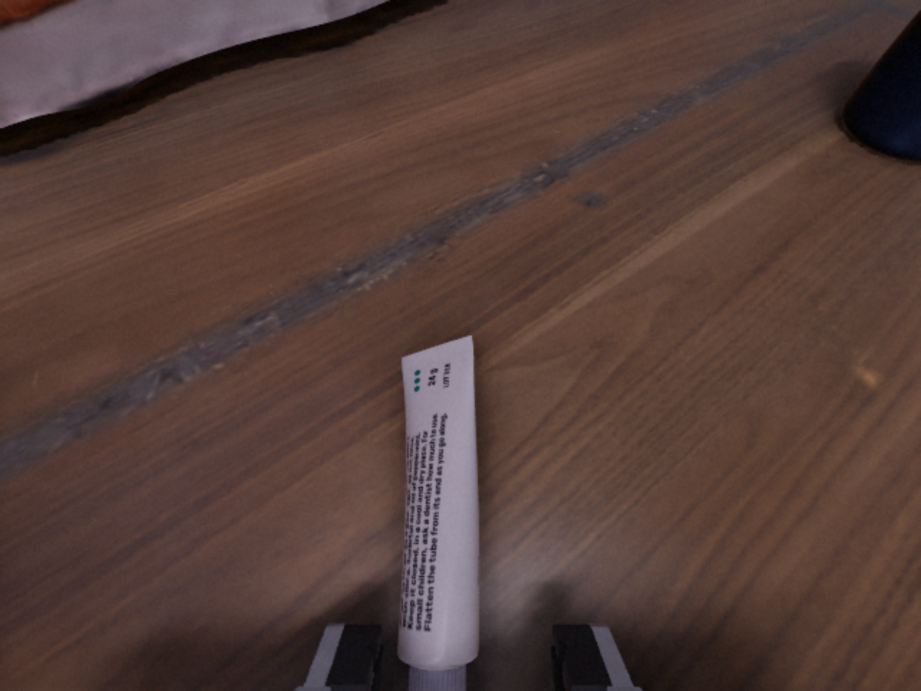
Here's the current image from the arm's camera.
The up/down offset of the white toothpaste tube at (435, 556) from the tool axis, in the tool frame, is 1.8 centimetres up.
The end effector reaches the spot at pixel (82, 434) with its fingertips after moving 15.5 centimetres left, 3.8 centimetres up and 5.1 centimetres forward.
The lateral offset of the white toothpaste tube at (435, 556) from the gripper fingertips is 1.0 centimetres left.
The side-to-side move that centers the gripper on the spot at pixel (792, 284) is 17.2 centimetres right.
To center the spot at pixel (787, 402) on the tool axis, the gripper moves 14.3 centimetres right and 4.6 centimetres up.
